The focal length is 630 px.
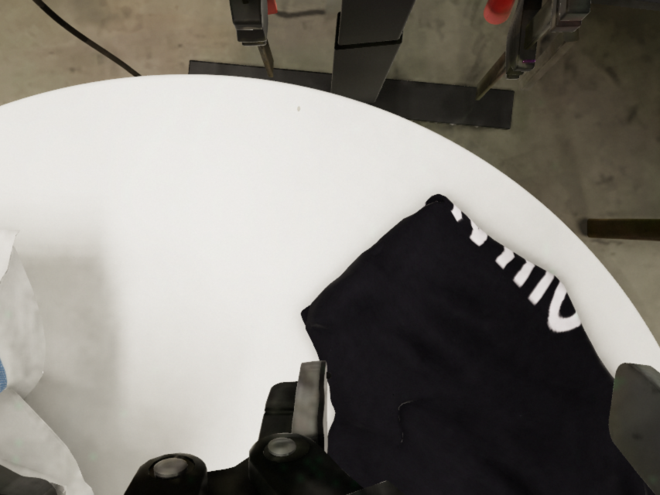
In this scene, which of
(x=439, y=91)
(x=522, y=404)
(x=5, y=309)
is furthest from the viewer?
(x=439, y=91)

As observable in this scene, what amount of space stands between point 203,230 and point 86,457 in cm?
20.9

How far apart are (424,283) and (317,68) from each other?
2.664 ft

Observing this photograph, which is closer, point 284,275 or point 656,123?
point 284,275

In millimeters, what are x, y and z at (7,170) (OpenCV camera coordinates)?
(-259, -62, 509)

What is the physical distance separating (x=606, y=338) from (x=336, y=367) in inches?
9.04

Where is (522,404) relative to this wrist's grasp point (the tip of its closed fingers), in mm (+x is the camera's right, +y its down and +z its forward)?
(117, 88, 328)

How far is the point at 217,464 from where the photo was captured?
519 mm

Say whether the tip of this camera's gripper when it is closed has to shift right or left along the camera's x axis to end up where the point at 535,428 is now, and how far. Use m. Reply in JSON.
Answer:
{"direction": "right", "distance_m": 0.127}

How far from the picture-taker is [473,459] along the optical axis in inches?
19.46

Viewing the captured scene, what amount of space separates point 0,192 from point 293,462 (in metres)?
0.485

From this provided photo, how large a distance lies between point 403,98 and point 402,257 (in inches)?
28.50

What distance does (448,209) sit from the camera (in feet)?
1.608

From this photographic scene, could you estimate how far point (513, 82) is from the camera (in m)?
1.215

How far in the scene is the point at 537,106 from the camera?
121.8 cm

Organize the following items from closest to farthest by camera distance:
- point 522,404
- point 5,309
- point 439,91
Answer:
point 5,309 → point 522,404 → point 439,91

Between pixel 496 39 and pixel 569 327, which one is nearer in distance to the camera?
pixel 569 327

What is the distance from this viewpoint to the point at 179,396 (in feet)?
1.696

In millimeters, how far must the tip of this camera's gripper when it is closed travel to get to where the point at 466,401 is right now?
350

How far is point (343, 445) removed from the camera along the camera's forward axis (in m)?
0.509

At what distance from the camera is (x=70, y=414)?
1.690ft

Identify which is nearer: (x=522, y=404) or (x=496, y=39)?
(x=522, y=404)

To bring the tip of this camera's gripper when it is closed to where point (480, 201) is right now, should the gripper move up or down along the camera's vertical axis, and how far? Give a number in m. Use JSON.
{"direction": "up", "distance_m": 0.074}

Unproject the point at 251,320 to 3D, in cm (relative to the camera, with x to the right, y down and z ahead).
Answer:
(-6.4, 6.0, 51.7)

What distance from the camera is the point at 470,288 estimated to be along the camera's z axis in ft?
1.610

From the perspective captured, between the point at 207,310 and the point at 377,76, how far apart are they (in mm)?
556

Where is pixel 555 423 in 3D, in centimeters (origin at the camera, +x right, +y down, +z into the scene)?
(17.7, 13.8, 48.7)
